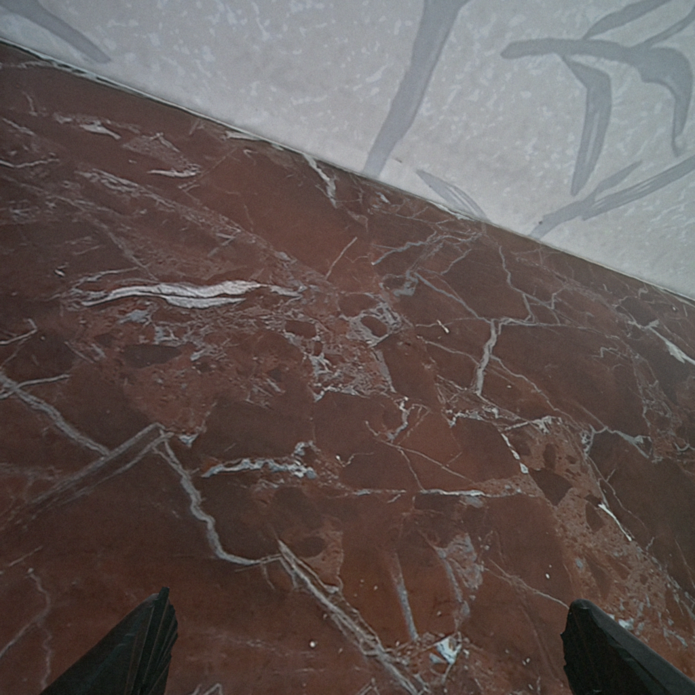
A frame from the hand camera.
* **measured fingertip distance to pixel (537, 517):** 21.8 cm.
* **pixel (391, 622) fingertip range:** 13.8 cm.
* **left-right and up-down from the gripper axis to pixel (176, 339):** Left by 9.7 cm / up by 0.5 cm.
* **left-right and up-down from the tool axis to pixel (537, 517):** Right by 11.0 cm / down by 10.4 cm.
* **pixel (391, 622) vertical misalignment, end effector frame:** Down by 10.4 cm.
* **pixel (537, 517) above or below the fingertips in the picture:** Above.
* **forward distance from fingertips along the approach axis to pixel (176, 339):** 17.0 cm.
